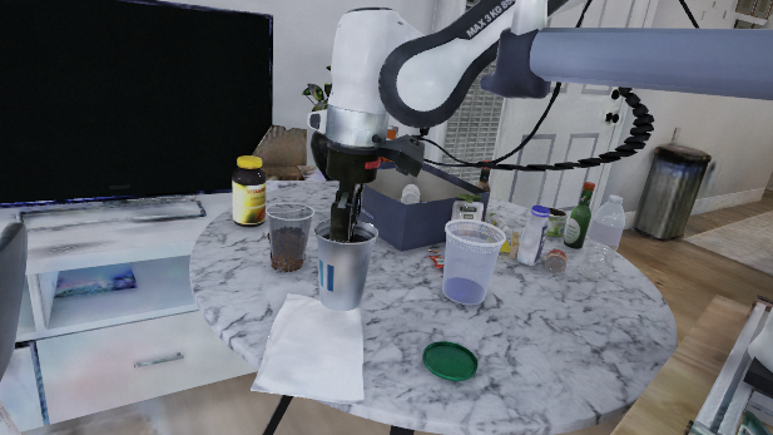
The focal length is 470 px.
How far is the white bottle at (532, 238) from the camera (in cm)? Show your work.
Real size ≈ 11.7 cm
Edges: (526, 264), (538, 217)
Size in pixels = sqrt((538 - 526)^2 + (264 - 217)^2) = 49 px
Distance from the camera = focal length * real size / size in pixels = 470 * 11.7 / 49 = 112.2 cm
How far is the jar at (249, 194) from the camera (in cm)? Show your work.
Real size ≈ 14.2 cm
Edges: (249, 169), (249, 228)
Size in pixels = 228 - 169 = 59 px
Distance from the camera = focal length * real size / size in pixels = 470 * 14.2 / 59 = 113.1 cm
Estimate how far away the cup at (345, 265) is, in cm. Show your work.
Real size ≈ 7.7 cm
Edges: (318, 265), (369, 265)
Size in pixels = 369 - 318 = 51 px
Distance from the camera = focal length * real size / size in pixels = 470 * 7.7 / 51 = 71.0 cm
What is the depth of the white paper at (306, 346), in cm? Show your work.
Real size ≈ 15.2 cm
Edges: (266, 341), (363, 355)
Size in pixels = sqrt((363 - 266)^2 + (355 - 341)^2) = 98 px
Distance from the camera = focal length * real size / size in pixels = 470 * 15.2 / 98 = 72.9 cm
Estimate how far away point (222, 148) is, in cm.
154.4
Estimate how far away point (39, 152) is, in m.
1.298
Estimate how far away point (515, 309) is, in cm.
92.4
